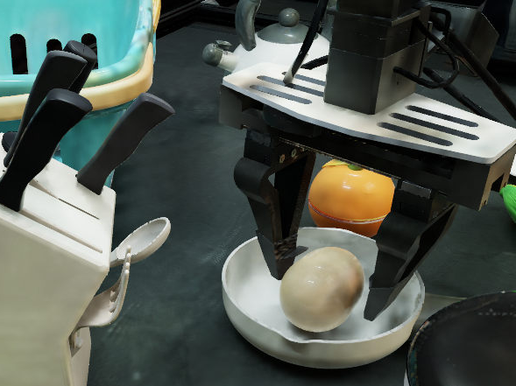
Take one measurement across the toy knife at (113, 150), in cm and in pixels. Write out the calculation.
Physical size ≈ 5.5 cm
Opposite edges: (82, 185), (161, 98)
Apparent size = √((161 − 82)² + (185 − 98)²) = 118 px
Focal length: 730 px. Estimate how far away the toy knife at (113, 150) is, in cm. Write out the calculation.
Depth = focal length × physical size ÷ apparent size = 730 × 5.5 ÷ 118 = 34.0 cm
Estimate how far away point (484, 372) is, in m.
0.248
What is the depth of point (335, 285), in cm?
40.1
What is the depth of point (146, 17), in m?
0.525
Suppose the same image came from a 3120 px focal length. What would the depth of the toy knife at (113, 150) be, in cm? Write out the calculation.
Depth = focal length × physical size ÷ apparent size = 3120 × 5.5 ÷ 118 = 145.4 cm
